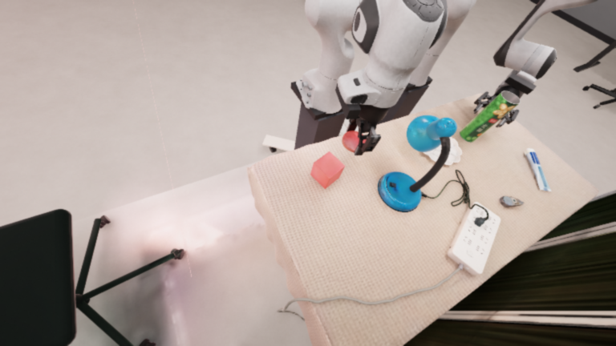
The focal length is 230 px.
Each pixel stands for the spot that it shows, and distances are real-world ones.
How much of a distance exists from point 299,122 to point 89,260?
1.183 meters

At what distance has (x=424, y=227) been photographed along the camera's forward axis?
0.701 metres

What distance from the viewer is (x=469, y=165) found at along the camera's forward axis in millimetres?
867

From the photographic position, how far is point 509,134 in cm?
99.8

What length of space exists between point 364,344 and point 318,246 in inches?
9.53

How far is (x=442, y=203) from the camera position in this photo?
759mm

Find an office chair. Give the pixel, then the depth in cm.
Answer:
(42, 297), 67.3 cm

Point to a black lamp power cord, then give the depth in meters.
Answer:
[468, 199], 0.774 meters

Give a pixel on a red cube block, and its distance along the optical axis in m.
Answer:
[322,173], 0.673 m

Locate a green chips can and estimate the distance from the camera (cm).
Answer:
(496, 105), 79.7 cm

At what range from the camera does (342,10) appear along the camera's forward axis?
1.914 feet

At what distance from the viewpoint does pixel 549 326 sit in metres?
0.609

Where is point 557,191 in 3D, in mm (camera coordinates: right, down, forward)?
(951, 72, 861)

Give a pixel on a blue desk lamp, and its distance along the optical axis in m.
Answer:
(405, 188), 0.734 m

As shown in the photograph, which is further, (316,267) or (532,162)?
(532,162)

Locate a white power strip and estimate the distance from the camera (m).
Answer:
[469,239], 0.670 m

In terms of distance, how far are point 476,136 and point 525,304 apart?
60.9 cm

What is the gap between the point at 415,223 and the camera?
2.314 feet

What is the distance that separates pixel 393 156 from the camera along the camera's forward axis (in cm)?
83.5

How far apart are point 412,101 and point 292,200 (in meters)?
0.873

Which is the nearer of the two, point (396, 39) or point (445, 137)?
point (396, 39)

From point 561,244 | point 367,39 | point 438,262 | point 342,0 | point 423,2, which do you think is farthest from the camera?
point 561,244

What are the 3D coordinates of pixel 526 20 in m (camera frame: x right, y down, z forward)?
(0.757, -0.529, 0.783)
